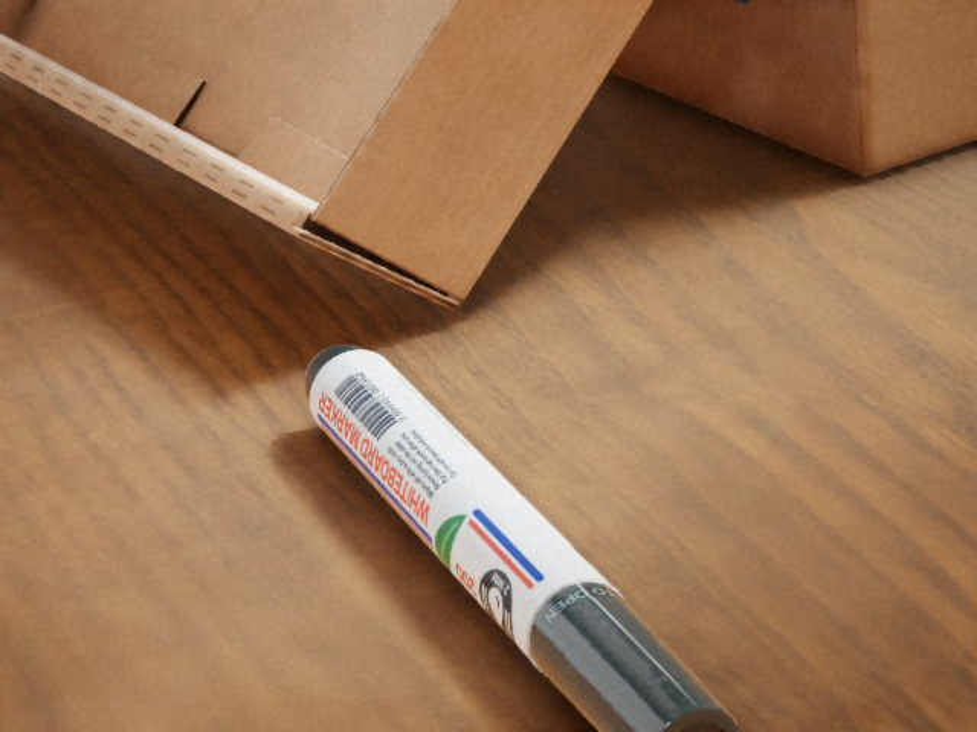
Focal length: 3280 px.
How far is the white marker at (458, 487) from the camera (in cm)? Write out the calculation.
True span ≈ 1.6 cm
Opposite edges: (415, 532), (486, 460)
Apparent span = √((486 - 415)² + (532 - 460)²) = 101 px
Depth = focal length · true span / apparent span = 3280 · 1.6 / 101 = 52.0 cm
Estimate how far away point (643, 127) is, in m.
0.677
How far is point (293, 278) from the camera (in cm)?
61.9
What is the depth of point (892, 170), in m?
0.642
